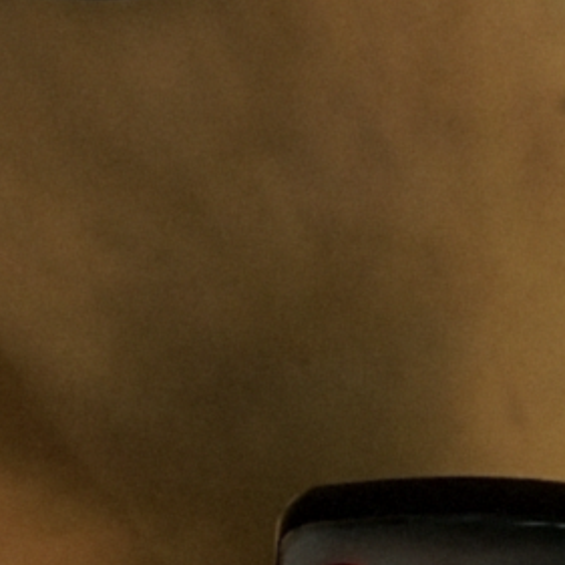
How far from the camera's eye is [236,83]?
0.121 m

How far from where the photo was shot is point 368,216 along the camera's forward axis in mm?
135

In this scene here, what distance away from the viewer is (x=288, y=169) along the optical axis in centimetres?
12.9

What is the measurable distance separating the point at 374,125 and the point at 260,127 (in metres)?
0.014

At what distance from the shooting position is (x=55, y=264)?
0.138 metres

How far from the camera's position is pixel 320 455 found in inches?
6.62

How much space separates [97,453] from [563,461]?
8.1 cm

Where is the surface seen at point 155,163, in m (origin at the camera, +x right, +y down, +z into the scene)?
(-0.016, -0.015, 0.128)

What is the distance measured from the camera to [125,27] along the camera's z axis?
0.380ft

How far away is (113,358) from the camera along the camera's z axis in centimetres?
15.1

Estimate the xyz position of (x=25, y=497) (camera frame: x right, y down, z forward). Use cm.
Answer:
(-4.5, 3.8, 17.2)

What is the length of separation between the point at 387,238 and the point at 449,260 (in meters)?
0.010

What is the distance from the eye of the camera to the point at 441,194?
0.133 meters

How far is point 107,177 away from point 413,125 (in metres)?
0.039

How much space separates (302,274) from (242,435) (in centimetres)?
3.6

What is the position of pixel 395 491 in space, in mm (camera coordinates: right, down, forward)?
(15, 28, 130)

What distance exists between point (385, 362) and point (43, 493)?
0.215 feet

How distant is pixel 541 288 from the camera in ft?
0.475
